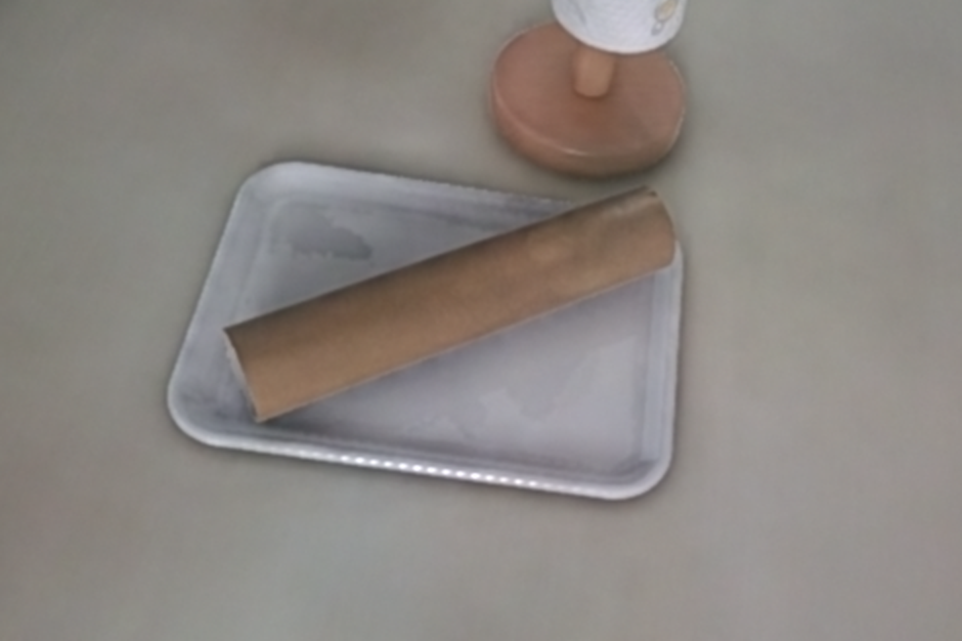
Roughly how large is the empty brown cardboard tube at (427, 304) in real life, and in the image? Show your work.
Real span ≈ 24.5 cm
Edges: (235, 377), (668, 214)
Apparent span = √((668 − 235)² + (377 − 214)²) = 463 px
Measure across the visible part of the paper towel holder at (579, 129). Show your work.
Real span ≈ 12.4 cm
Edges: (491, 79), (678, 129)
Apparent span = √((678 − 491)² + (129 − 79)²) = 194 px
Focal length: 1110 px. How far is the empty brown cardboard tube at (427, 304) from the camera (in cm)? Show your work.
Distance = focal length × real span ÷ apparent span = 1110 × 24.5 ÷ 463 = 58.7 cm
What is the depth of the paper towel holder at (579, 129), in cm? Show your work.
Distance = focal length × real span ÷ apparent span = 1110 × 12.4 ÷ 194 = 70.9 cm
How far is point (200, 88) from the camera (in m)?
0.702
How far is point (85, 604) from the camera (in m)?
0.511
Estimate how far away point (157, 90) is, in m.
0.696
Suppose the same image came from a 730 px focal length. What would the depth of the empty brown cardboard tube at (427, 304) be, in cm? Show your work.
Distance = focal length × real span ÷ apparent span = 730 × 24.5 ÷ 463 = 38.6 cm
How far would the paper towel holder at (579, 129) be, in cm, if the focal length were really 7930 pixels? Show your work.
Distance = focal length × real span ÷ apparent span = 7930 × 12.4 ÷ 194 = 506.9 cm
